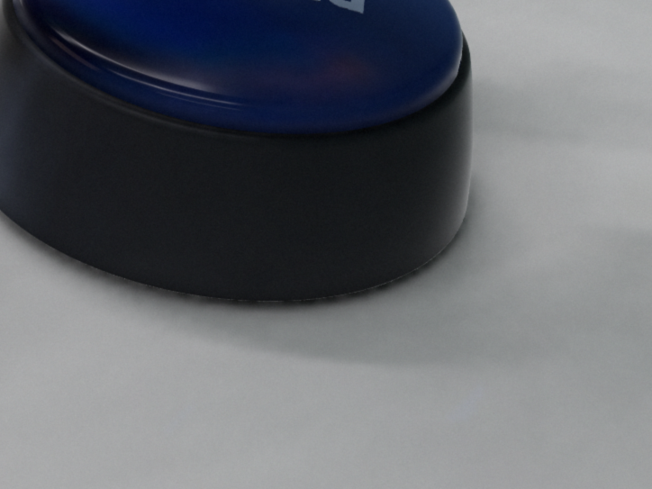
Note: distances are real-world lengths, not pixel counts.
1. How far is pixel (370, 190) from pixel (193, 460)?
about 0.058 m
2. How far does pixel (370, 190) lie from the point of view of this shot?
about 0.361 m
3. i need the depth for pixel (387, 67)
about 0.365 m
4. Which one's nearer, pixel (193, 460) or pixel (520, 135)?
pixel (193, 460)
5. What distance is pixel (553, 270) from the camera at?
about 0.387 m
